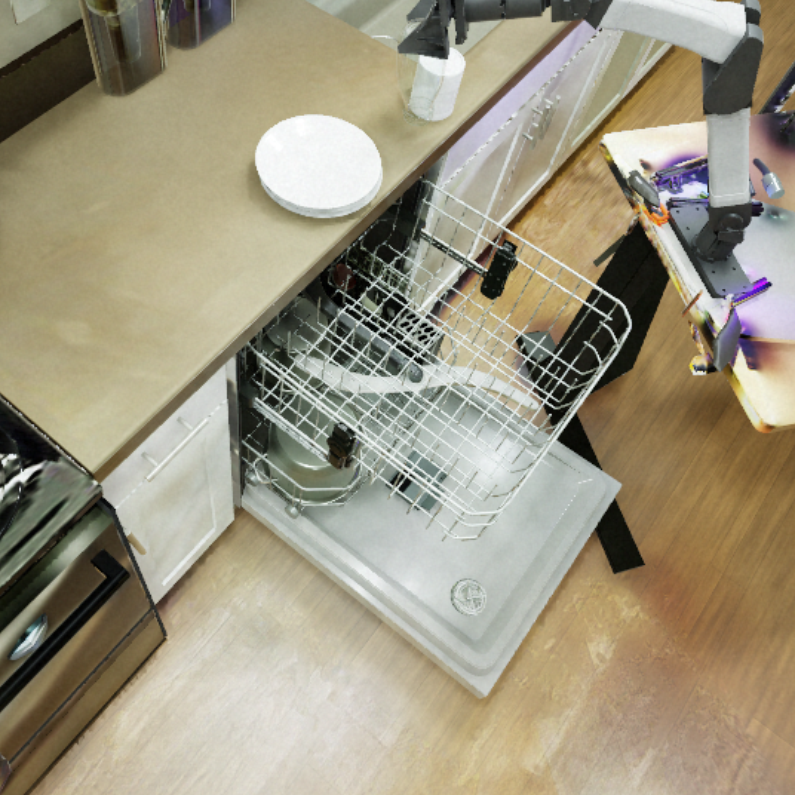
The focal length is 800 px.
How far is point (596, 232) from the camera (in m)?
2.50
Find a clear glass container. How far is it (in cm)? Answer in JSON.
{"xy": [426, 83], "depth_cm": 123.4}
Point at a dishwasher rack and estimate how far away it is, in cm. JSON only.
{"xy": [318, 370], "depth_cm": 154.9}
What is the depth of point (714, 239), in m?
1.36
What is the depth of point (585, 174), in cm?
262.1
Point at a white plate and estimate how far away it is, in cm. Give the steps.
Pixel: (289, 166)
Edge pixels: (255, 162), (381, 162)
Apparent span = 381 - 255 = 126 px
Actual span ≈ 20.5 cm
Distance = focal length × actual span / apparent span = 800 × 20.5 / 126 = 130.2 cm
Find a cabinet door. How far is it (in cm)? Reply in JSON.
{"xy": [487, 175], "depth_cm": 187.3}
